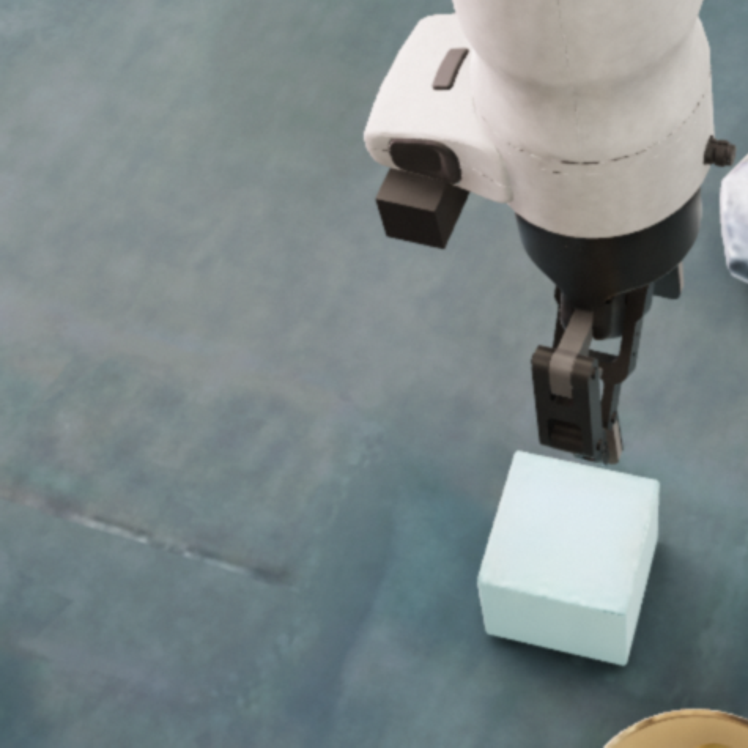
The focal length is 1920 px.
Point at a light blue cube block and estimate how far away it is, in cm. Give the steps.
Location: (566, 583)
Edge pixels: (546, 646), (588, 466)
Size in pixels = sqrt((588 - 546)^2 + (646 - 466)^2) = 185 px
Real size ≈ 9.3 cm
Distance from the camera = focal length * real size / size in pixels = 1920 * 9.3 / 185 = 96.5 cm
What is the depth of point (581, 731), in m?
0.922
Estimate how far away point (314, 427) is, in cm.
101.0
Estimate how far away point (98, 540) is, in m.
0.986
